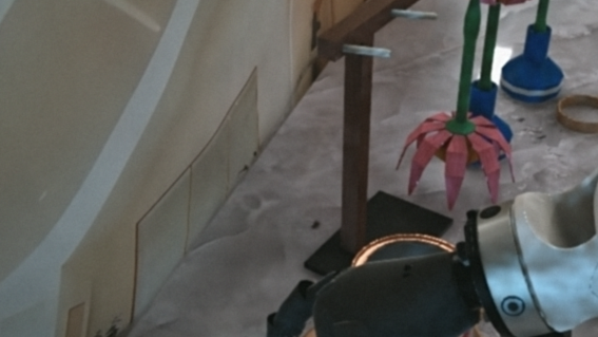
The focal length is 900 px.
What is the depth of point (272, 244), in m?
1.02
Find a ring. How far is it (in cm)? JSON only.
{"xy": [593, 128], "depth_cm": 117.9}
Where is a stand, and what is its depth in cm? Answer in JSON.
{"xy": [390, 208], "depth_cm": 105.5}
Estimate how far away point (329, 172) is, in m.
1.13
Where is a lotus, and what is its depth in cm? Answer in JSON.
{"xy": [457, 133], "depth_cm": 100.1}
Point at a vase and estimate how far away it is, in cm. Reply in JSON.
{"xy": [540, 86], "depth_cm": 122.9}
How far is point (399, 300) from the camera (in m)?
0.53
